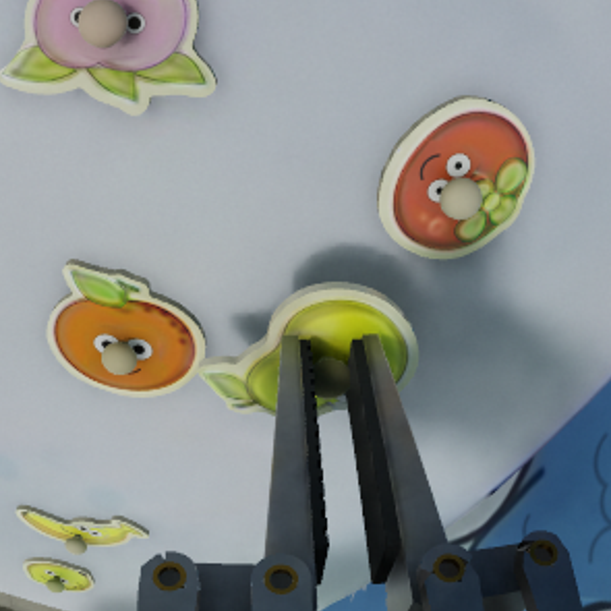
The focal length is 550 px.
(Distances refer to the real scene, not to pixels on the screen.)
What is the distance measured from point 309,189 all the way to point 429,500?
0.309 feet

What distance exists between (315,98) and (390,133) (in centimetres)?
2.4

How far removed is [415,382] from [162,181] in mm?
123

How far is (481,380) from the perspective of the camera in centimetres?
21.4

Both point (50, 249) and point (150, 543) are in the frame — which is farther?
point (150, 543)

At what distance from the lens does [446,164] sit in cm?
15.3

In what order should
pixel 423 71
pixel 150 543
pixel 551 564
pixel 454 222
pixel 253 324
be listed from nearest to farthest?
pixel 551 564 < pixel 423 71 < pixel 454 222 < pixel 253 324 < pixel 150 543

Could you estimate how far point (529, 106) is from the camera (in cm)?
14.6

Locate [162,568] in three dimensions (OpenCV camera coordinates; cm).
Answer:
(-2.4, 4.7, 8.8)

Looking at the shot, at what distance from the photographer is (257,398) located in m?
0.166

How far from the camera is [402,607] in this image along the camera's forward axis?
0.096 m

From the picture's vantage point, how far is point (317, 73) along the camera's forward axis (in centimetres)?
13.8

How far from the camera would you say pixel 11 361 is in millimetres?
196

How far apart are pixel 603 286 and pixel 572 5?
0.106 metres

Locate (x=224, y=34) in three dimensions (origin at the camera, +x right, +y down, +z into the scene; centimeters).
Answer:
(-2.0, -7.1, 13.0)

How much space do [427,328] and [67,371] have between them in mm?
138

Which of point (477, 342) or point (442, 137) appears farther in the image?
point (477, 342)

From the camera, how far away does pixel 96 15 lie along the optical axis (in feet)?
0.363

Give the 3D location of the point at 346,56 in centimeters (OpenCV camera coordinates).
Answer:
(1.2, -6.6, 13.6)

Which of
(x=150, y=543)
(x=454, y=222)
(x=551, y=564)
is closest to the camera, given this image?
(x=551, y=564)

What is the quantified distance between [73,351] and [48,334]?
0.011 meters

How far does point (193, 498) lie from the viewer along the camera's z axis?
256 mm

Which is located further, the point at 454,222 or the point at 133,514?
the point at 133,514
